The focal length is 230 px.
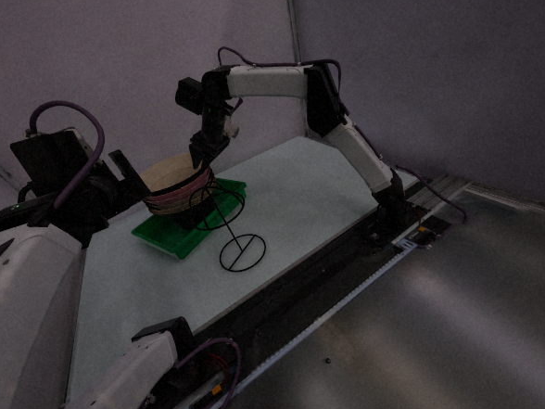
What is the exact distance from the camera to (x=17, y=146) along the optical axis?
0.929 ft

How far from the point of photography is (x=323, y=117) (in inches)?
18.96

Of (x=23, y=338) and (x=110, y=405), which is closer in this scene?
(x=23, y=338)

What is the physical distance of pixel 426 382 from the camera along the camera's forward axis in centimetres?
37.3

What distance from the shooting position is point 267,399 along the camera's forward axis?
0.407 m

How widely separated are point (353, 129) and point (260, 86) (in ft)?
0.727

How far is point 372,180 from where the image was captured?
55.7 centimetres

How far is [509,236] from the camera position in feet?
1.769

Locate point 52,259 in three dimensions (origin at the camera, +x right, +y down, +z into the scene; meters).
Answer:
(-0.218, 0.055, 0.235)

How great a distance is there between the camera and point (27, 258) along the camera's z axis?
216mm

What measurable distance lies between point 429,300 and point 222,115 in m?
0.630

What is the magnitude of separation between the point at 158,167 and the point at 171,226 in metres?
0.225

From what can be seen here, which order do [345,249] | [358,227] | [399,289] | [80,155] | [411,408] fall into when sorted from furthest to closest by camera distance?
[358,227]
[345,249]
[399,289]
[411,408]
[80,155]

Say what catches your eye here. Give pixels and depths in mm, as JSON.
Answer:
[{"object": "bucket hat", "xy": [198, 181], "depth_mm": 740}]

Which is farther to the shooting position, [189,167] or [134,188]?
[189,167]

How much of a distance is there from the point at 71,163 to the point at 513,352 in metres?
0.741

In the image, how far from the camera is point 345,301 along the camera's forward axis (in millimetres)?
506

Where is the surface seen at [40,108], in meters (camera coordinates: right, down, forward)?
(-0.315, -0.130, 0.328)
